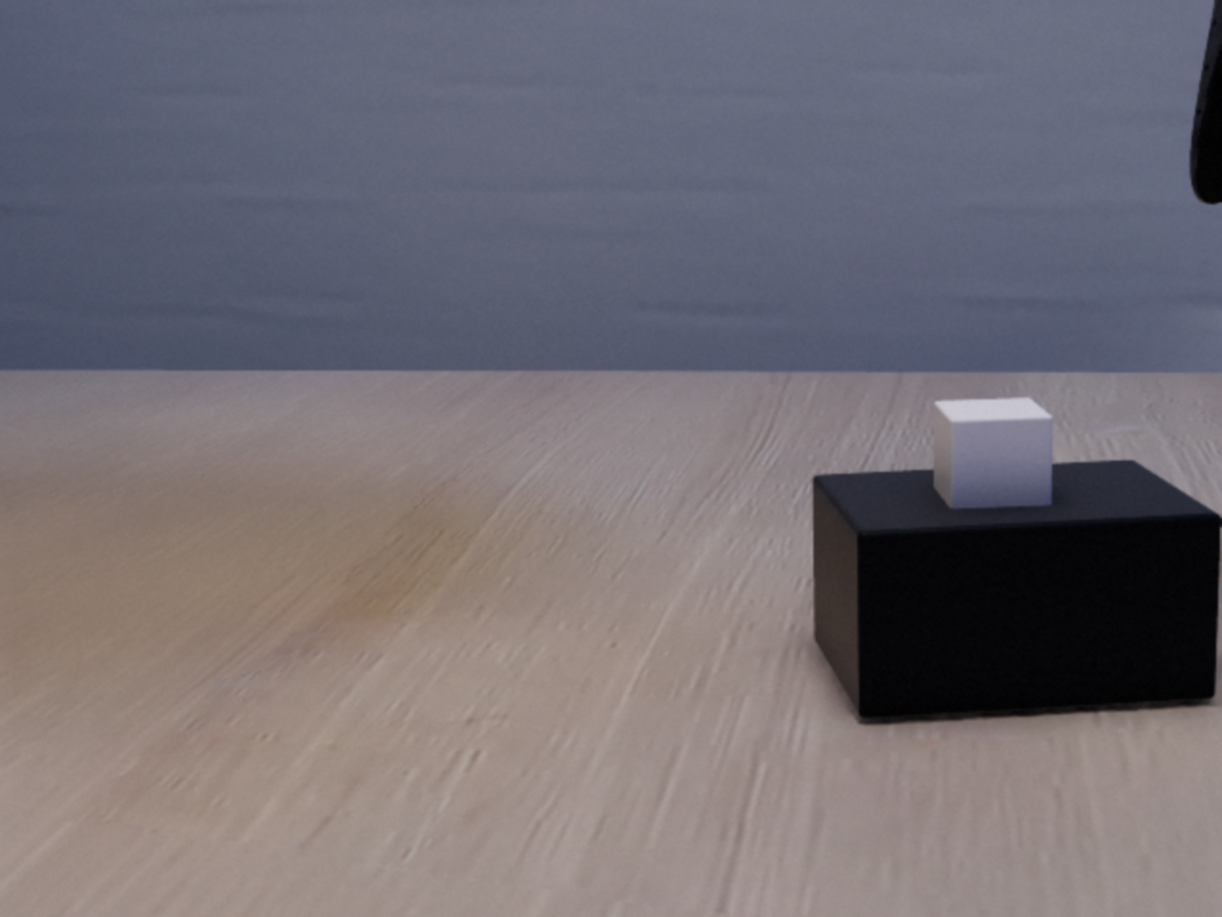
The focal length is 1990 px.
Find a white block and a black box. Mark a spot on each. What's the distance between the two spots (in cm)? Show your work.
White block: pixel (988, 459), depth ≈ 38.6 cm
Black box: pixel (927, 597), depth ≈ 37.6 cm
Difference across the image ≈ 2.9 cm
Depth difference = 38.6 − 37.6 = 1.0 cm
Total distance = √(difference across the image² + depth difference²) = √(2.9² + 1.0²) = 3.1 cm
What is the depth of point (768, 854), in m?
0.323
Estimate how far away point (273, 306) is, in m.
0.860
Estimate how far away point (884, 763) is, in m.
0.361
